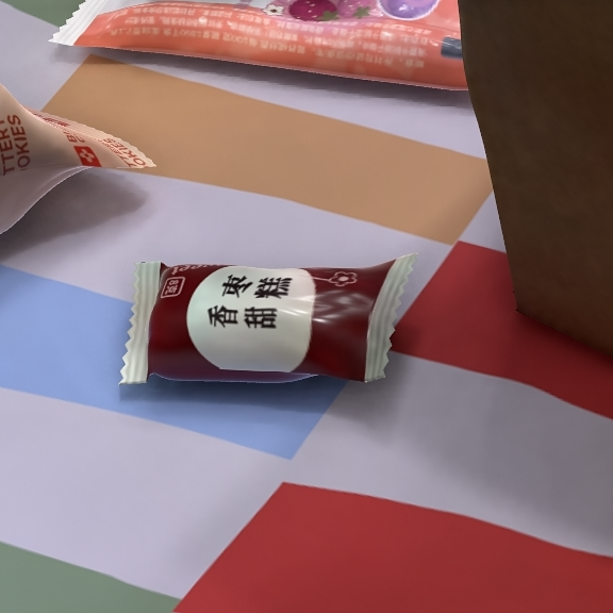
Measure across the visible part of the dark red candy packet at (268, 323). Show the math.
Physical size ~ 2.3 cm
Edges: (267, 269), (271, 382)
Size in pixels = sqrt((271 - 267)**2 + (382 - 269)**2) = 113 px
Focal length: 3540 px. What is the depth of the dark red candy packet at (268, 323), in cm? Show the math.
Depth = focal length * physical size / size in pixels = 3540 * 2.3 / 113 = 72.1 cm
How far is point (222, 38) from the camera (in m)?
0.803
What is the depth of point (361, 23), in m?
0.790
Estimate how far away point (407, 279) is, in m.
0.718
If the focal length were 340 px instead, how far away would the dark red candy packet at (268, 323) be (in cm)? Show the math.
Depth = focal length * physical size / size in pixels = 340 * 2.3 / 113 = 6.9 cm
